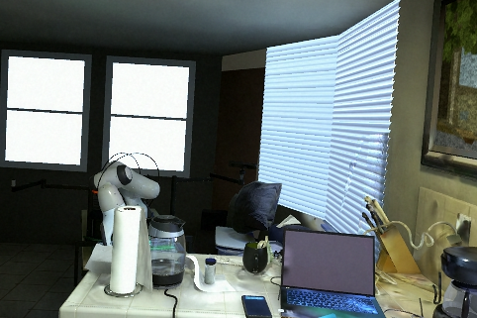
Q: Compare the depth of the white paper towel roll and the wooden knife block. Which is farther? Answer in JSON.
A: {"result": "wooden knife block"}
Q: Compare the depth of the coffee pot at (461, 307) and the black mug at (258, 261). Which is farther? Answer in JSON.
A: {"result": "black mug"}
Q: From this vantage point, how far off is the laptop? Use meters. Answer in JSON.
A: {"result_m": 1.45}
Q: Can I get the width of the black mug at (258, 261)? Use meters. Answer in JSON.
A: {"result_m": 0.10}
